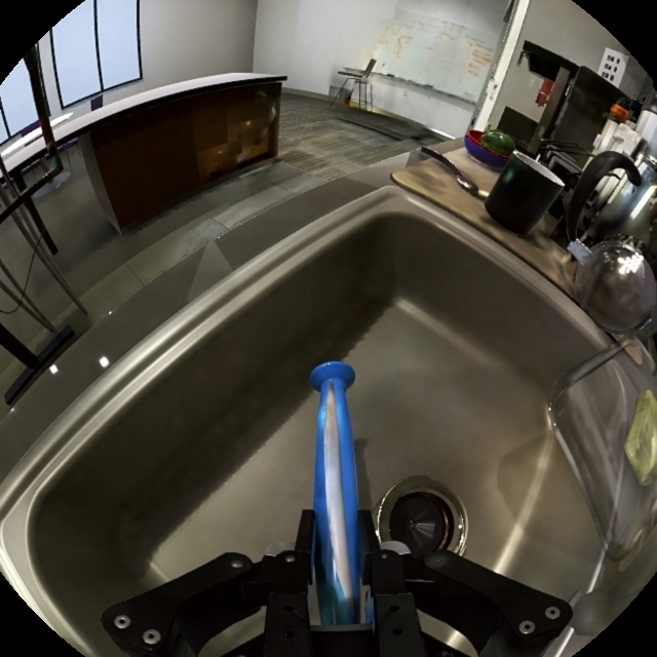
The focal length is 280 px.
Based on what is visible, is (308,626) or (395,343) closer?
(308,626)

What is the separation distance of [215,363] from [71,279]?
1.809m

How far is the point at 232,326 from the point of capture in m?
0.184

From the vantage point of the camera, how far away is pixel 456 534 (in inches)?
8.87

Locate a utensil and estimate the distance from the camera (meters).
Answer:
(431, 152), 0.418 meters

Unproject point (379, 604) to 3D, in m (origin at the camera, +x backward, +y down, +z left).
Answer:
(-0.050, 0.076, -0.014)

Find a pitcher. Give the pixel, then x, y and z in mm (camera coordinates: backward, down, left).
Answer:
(620, 206), at (-173, -138, -332)

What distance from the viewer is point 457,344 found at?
1.160 ft

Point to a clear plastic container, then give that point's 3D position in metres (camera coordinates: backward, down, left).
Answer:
[594,439], at (-0.149, 0.095, -0.226)

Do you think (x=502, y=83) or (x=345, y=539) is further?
(x=502, y=83)

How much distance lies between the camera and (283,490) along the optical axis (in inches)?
9.21

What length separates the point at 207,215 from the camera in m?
1.605

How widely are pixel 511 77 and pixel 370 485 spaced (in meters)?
1.776

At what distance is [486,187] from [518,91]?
1265mm

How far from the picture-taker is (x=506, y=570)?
180 mm

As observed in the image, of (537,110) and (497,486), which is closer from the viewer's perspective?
(497,486)

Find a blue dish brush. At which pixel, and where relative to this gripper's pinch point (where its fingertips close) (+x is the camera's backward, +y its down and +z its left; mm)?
[331,424], offset (-29, -48, 2)

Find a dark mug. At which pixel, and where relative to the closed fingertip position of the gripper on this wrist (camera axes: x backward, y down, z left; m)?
(522, 215), offset (-0.167, -0.249, -0.250)

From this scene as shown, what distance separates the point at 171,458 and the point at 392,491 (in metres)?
0.213

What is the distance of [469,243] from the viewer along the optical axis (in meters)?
0.277

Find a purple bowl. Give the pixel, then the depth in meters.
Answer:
[478, 153], 0.467 meters

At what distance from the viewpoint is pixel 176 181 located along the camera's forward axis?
1467 millimetres

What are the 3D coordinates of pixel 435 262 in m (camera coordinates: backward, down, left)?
(-0.318, -0.080, -0.130)
